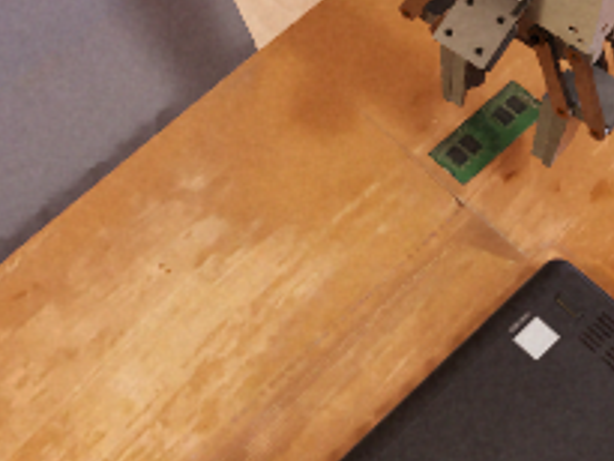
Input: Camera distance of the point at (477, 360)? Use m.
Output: 0.600 m
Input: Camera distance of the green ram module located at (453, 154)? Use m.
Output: 0.679 m
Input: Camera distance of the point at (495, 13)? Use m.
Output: 0.513 m
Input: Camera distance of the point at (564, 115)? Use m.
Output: 0.568 m
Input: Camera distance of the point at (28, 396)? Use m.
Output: 0.634 m
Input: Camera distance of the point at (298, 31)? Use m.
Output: 0.724 m
